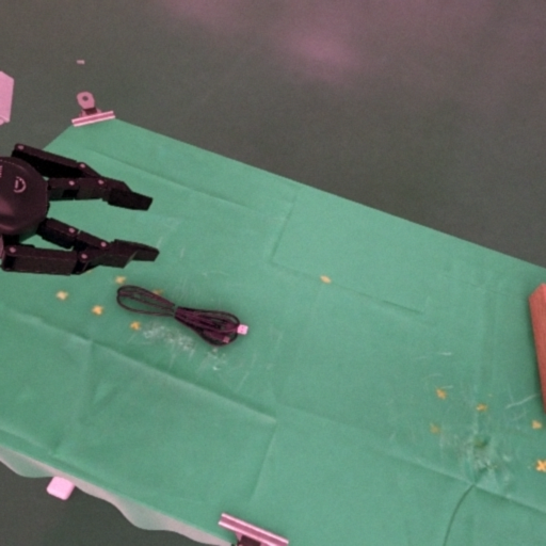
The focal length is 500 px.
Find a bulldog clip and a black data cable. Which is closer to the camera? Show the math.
Bulldog clip: at (95, 115), depth ≈ 93.3 cm
Black data cable: at (219, 334), depth ≈ 66.8 cm
Depths: 66.8 < 93.3
Closer to the camera: black data cable
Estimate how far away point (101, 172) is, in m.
0.853
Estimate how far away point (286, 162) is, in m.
2.035
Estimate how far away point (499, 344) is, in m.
0.747
